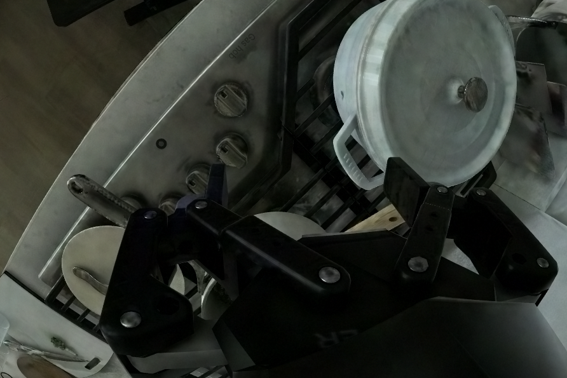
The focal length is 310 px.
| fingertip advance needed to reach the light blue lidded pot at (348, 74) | 16.4 centimetres. |
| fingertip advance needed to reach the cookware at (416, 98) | 12.6 centimetres. |
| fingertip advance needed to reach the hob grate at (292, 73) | 23.5 centimetres. |
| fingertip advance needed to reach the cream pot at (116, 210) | 8.4 centimetres. |
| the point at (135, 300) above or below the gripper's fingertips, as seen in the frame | Below. |
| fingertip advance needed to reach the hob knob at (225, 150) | 21.0 centimetres. |
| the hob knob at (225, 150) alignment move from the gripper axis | Left: 5.7 centimetres and down: 7.8 centimetres. |
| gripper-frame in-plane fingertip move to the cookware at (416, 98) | Right: 14.3 centimetres and up: 1.3 centimetres. |
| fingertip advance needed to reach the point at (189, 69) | 26.9 centimetres. |
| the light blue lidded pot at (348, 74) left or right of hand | Right. |
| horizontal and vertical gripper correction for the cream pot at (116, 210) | Left: 15.8 centimetres and down: 8.7 centimetres. |
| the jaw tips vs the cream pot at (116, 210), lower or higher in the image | Higher. |
